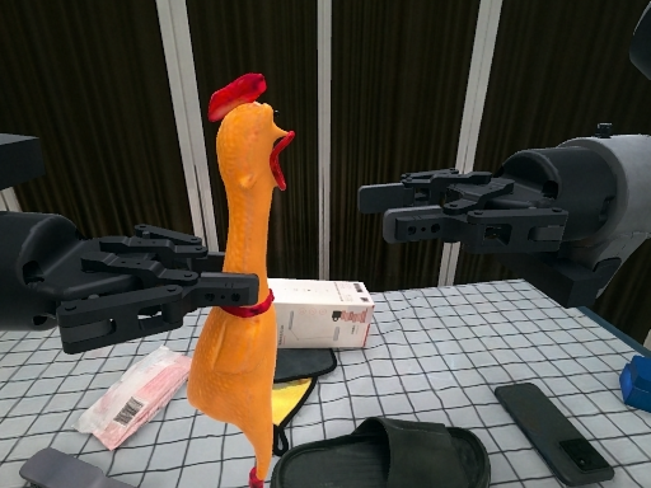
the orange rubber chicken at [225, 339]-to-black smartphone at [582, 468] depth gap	19.8 cm
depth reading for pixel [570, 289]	25.9 cm
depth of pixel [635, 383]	52.1 cm
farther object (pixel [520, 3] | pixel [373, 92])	pixel [373, 92]
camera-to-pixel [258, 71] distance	92.8 cm
